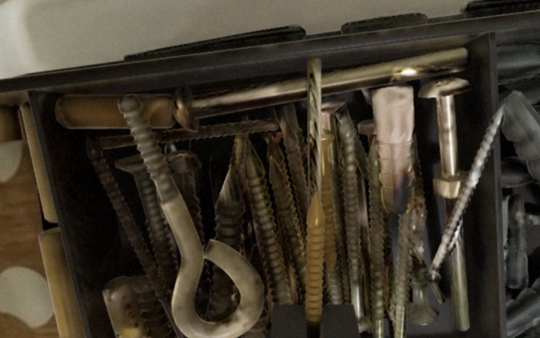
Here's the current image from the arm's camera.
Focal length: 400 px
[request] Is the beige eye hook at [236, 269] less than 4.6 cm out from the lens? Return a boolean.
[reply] False
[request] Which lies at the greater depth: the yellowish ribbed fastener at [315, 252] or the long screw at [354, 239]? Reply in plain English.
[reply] As for the yellowish ribbed fastener at [315, 252] and the long screw at [354, 239], the farther away is the long screw.
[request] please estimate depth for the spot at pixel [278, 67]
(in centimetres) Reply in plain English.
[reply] The z-distance from the camera to the spot at pixel [278, 67] is 9.5 cm.
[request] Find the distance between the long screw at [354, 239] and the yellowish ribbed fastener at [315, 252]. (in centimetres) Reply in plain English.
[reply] A string stretched from the long screw at [354, 239] to the yellowish ribbed fastener at [315, 252] would measure 2.6 cm.
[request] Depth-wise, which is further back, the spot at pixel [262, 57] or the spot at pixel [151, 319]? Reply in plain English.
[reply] Ranking the spot at pixel [262, 57] and the spot at pixel [151, 319] by depth, the farther comes out as the spot at pixel [151, 319].
